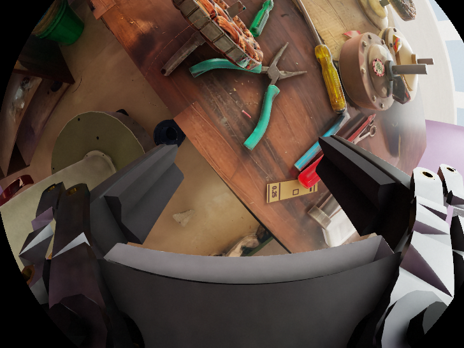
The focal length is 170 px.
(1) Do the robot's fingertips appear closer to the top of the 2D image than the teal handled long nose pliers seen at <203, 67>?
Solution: no
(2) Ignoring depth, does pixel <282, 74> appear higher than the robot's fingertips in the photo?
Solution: yes
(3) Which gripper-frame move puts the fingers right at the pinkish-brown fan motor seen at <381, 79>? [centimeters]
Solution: right: 21.3 cm; up: 8.2 cm; forward: 12.8 cm
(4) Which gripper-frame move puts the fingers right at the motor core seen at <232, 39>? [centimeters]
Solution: left: 1.2 cm; up: 7.8 cm; forward: 3.1 cm
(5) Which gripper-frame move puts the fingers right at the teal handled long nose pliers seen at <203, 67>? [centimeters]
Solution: left: 5.5 cm; up: 6.9 cm; forward: 11.1 cm
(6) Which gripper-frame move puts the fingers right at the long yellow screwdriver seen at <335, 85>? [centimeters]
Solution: right: 13.6 cm; up: 5.7 cm; forward: 15.3 cm
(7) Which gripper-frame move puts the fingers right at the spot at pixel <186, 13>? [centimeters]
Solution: left: 4.4 cm; up: 9.9 cm; forward: 1.6 cm
